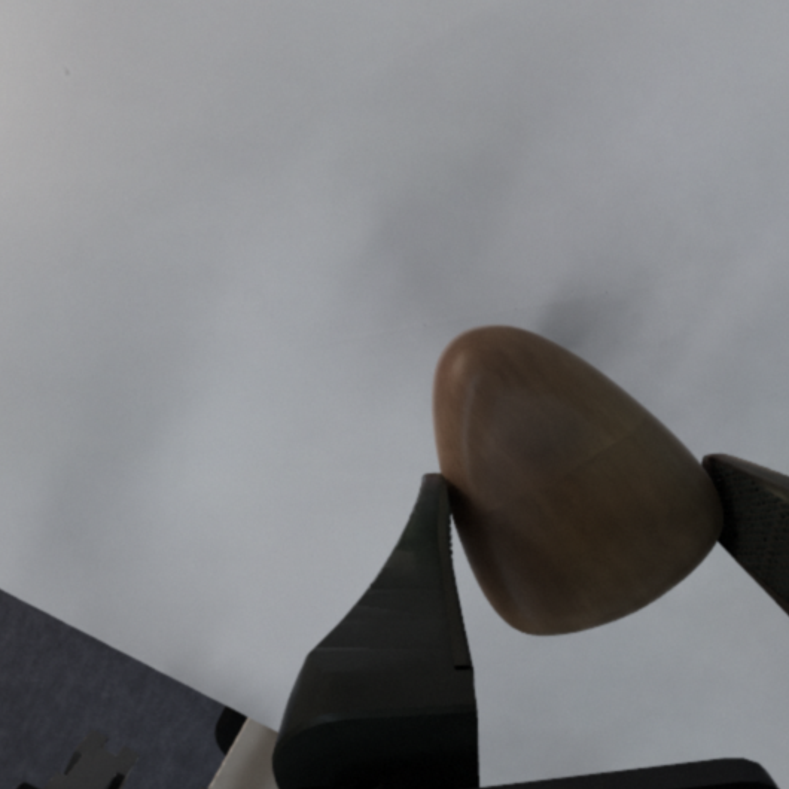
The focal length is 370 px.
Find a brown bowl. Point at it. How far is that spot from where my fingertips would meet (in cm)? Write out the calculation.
Where the fingertips would meet: at (571, 489), depth ≈ 11.6 cm
Brown bowl: at (599, 539), depth ≈ 10.1 cm
Ahead = object depth − fingertip depth = 10.1 − 11.6 = -1.5 cm
Right of the fingertips ≈ 0.1 cm
Down from the fingertips ≈ 0.8 cm
Straight-line distance = √(ahead² + right² + down²) = √((-1.5)² + 0.1² + 0.8²) = 1.7 cm
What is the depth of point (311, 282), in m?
0.203
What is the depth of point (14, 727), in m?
1.102
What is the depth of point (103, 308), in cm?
20.9
